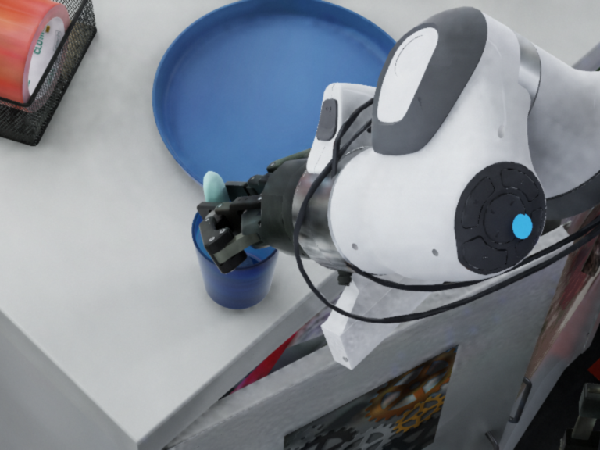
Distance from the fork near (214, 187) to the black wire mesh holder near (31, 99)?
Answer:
0.7ft.
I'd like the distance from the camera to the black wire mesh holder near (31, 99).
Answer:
4.3ft.
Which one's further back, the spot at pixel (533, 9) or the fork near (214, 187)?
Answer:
The spot at pixel (533, 9).
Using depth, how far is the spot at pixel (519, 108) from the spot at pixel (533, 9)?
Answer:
1.8ft.
